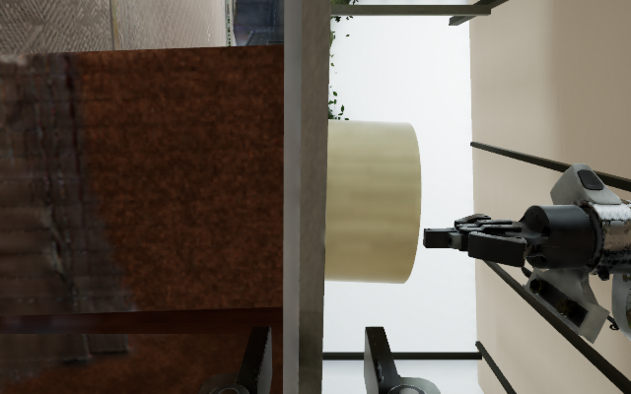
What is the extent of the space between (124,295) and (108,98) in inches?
5.65

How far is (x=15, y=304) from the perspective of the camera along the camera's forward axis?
32.9 cm

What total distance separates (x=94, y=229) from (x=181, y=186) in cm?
7.3

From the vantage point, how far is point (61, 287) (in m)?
0.326

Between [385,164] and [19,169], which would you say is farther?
[19,169]

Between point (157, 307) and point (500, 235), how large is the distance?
0.365 meters

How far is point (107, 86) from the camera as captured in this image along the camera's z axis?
29.8 cm

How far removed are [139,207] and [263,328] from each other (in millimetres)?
192

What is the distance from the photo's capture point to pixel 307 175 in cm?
14.2

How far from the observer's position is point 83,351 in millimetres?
346

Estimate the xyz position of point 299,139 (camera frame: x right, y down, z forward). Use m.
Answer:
(-0.007, -0.024, 0.184)

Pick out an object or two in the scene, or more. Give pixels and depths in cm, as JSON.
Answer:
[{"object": "light grey rectangular tile", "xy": [312, 155], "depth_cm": 13.8}]

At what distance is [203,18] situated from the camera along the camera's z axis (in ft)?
3.790

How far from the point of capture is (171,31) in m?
0.898

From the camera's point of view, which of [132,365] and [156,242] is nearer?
[156,242]

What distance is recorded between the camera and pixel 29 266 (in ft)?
1.060

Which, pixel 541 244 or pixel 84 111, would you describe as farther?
pixel 541 244

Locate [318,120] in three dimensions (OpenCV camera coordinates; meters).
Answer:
(0.001, -0.023, 0.133)
